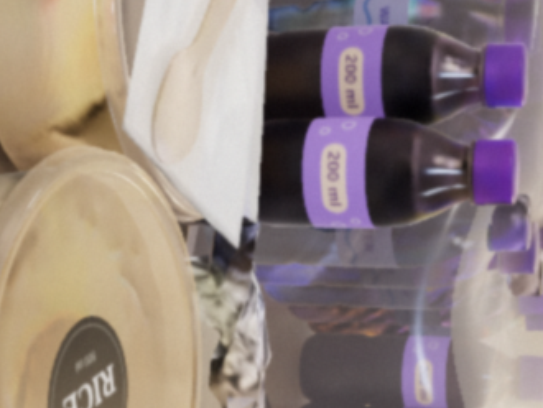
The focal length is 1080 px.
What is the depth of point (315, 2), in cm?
55.5
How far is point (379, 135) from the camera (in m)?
0.468
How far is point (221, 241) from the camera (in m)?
0.467
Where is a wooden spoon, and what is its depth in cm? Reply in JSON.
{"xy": [178, 78], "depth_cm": 37.0}
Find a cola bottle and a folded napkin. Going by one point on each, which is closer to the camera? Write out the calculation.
Cola bottle: at (359, 160), depth ≈ 46.6 cm
Folded napkin: at (176, 22), depth ≈ 37.1 cm
Comparison: 37.1 < 46.6
Answer: folded napkin
